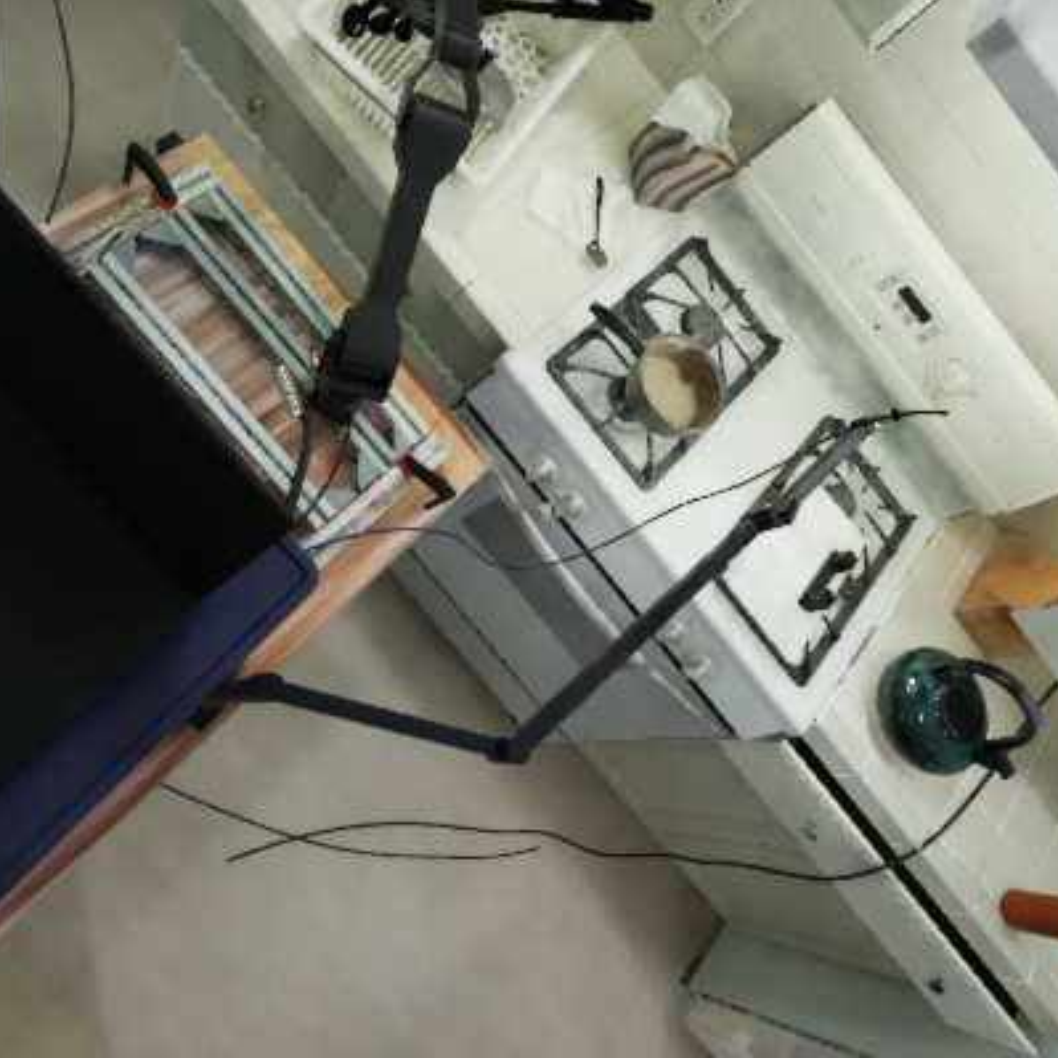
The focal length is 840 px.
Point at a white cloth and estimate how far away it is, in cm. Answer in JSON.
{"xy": [571, 192], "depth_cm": 137.2}
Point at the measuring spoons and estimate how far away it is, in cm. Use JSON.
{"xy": [383, 19], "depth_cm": 125.5}
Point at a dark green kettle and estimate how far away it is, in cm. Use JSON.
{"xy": [918, 730], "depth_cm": 130.7}
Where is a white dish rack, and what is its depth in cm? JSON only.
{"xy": [486, 171], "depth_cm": 117.7}
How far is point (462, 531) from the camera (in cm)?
161.7
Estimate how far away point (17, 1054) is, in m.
1.598
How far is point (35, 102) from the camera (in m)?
2.017
